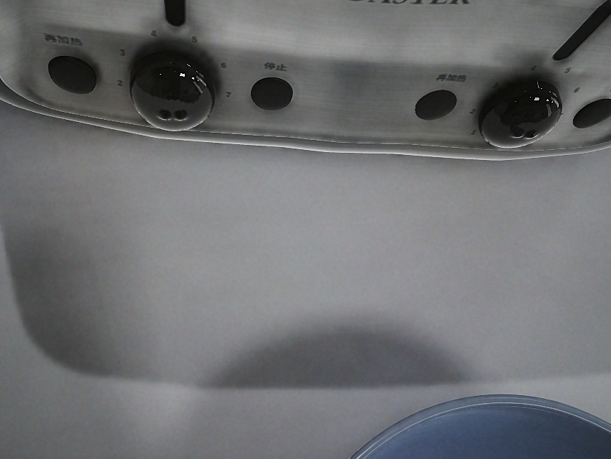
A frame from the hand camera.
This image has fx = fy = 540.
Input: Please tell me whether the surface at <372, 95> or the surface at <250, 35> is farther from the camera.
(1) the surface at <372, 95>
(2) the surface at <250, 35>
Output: (1) the surface at <372, 95>
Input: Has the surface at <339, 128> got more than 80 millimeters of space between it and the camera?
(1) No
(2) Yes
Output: (2) Yes
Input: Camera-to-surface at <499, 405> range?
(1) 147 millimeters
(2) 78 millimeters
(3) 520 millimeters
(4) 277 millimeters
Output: (1) 147 millimeters
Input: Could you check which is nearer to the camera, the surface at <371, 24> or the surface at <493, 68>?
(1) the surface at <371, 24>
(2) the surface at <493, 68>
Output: (1) the surface at <371, 24>
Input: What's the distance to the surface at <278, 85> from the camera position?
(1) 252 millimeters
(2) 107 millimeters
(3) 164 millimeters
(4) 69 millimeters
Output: (3) 164 millimeters
